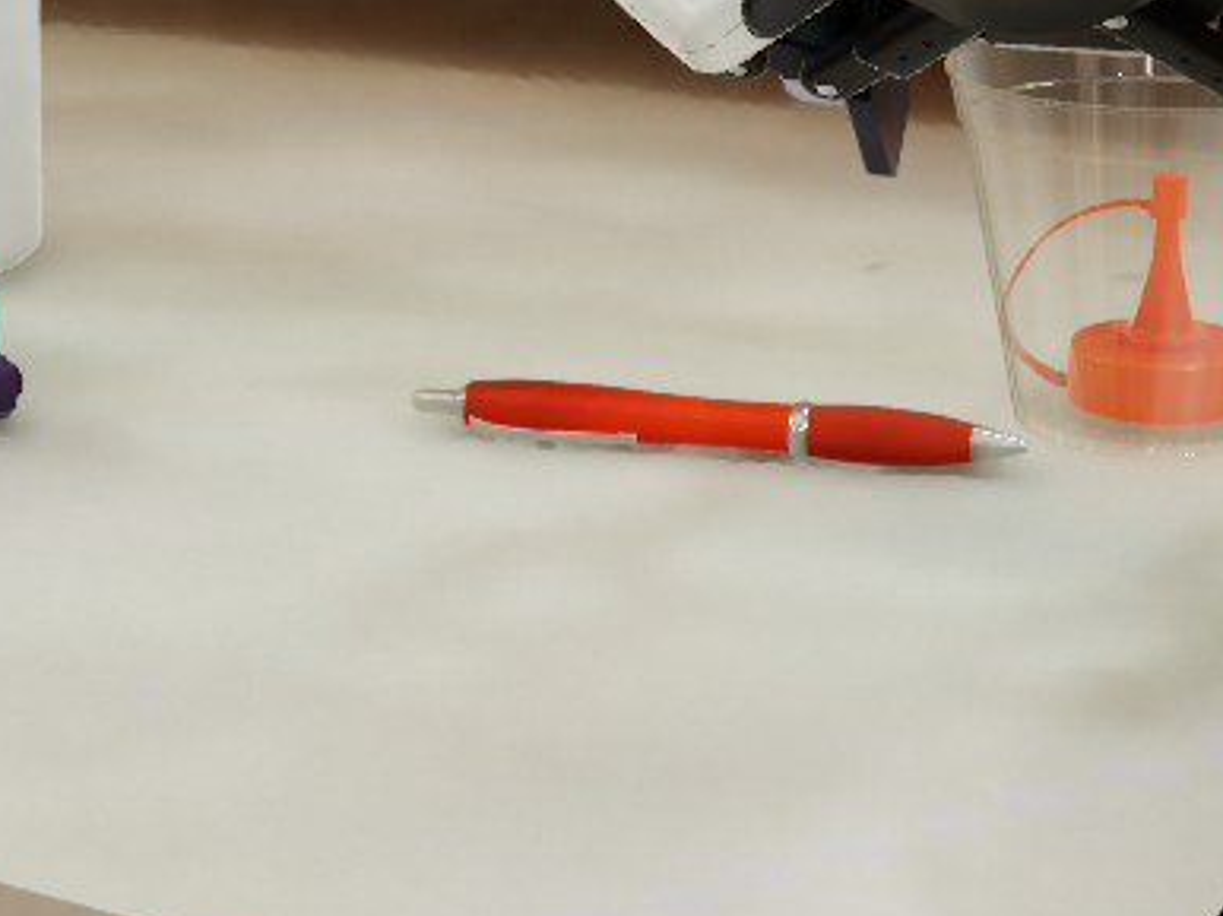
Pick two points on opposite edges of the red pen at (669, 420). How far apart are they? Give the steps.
Actual size ≈ 13.7 cm
Edges: (412, 400), (1029, 448)
Size in pixels = √((1029 − 412)² + (448 − 400)²) = 619 px
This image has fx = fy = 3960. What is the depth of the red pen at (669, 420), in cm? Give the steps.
Distance = focal length × actual size ÷ size in pixels = 3960 × 13.7 ÷ 619 = 87.6 cm
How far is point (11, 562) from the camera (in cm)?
81.9
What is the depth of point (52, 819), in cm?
68.8
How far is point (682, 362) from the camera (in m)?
0.944
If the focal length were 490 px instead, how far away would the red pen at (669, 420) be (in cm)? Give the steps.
Distance = focal length × actual size ÷ size in pixels = 490 × 13.7 ÷ 619 = 10.8 cm
